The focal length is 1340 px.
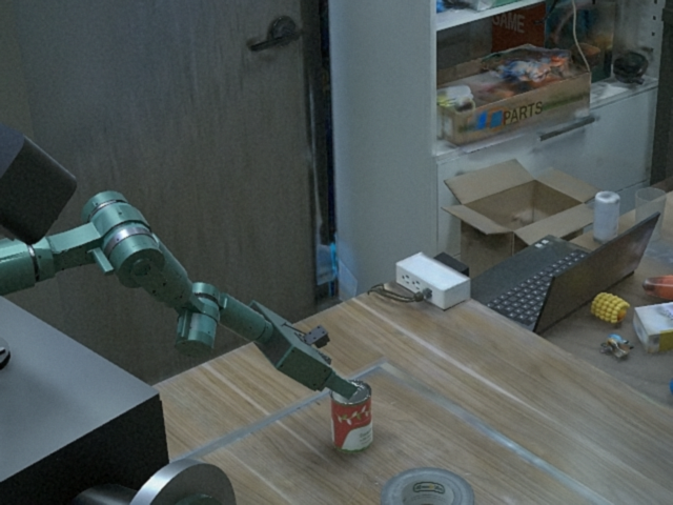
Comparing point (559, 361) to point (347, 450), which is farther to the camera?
point (559, 361)

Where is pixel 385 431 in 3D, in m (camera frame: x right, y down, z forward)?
(0.081, 0.296, 2.215)

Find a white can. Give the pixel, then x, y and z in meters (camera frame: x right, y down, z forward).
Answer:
[603, 225], at (0.575, -0.058, 2.891)

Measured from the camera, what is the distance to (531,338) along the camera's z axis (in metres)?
2.444

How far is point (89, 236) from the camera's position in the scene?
164.0 cm

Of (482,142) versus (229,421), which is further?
(482,142)

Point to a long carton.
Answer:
(493, 114)

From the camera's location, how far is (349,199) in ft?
13.315

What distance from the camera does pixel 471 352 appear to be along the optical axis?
7.904 ft

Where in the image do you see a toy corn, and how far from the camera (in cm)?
[608, 307], 261.5 cm

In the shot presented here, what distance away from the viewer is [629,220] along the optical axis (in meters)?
3.008

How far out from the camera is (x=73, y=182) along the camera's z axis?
1097mm

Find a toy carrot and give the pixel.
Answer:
(661, 285)

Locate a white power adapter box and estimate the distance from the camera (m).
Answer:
[413,271], 2.577 m

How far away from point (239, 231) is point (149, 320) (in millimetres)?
360

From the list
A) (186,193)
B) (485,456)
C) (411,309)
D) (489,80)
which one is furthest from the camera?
(489,80)

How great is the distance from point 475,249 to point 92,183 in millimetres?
1000

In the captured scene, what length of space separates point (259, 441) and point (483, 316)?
54.3 cm

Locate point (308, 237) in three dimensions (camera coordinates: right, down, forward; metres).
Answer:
(-0.084, -0.046, 4.023)

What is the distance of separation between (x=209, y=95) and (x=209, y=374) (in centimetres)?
137.3

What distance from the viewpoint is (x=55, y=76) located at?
3.270 meters

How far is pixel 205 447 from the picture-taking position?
219.6cm
